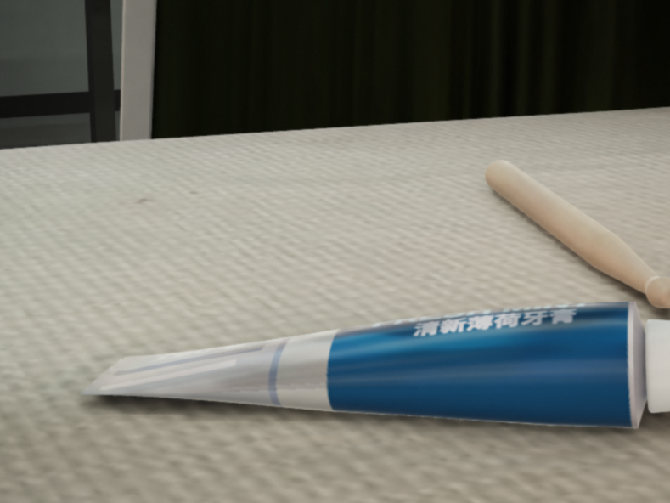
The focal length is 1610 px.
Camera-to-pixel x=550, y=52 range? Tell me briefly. About 4.0 ft from the camera.
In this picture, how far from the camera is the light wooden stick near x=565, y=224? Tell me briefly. 2.2 ft.
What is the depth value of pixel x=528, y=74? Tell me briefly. 4.0 ft or so.
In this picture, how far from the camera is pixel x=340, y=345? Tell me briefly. 1.5 ft or so.
